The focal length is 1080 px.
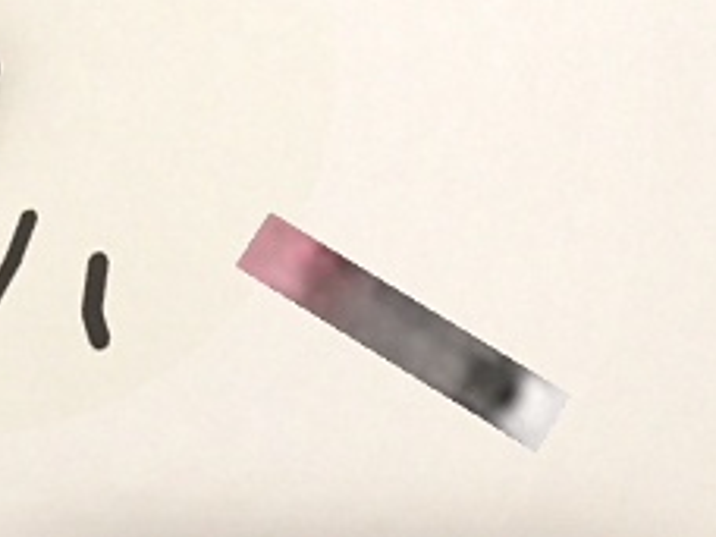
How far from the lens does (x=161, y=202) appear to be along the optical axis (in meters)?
0.141

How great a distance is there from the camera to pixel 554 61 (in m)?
0.147

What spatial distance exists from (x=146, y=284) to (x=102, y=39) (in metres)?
0.034

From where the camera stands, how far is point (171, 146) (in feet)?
0.468

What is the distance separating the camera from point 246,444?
136mm

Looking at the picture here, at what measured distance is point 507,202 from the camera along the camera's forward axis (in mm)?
143

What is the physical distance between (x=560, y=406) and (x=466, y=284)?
1.9cm

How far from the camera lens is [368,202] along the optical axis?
0.142m

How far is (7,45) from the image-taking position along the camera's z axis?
0.473ft

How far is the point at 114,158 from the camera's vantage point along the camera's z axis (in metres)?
0.142

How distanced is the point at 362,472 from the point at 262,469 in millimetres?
13

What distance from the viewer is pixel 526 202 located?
143mm

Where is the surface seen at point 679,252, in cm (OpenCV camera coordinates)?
(4.2, -0.2, 14.3)

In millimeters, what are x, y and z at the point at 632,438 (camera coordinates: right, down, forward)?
(34, 21, 138)

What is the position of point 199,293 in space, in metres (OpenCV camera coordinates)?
(-0.021, 0.003, 0.139)

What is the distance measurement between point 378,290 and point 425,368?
0.038 feet
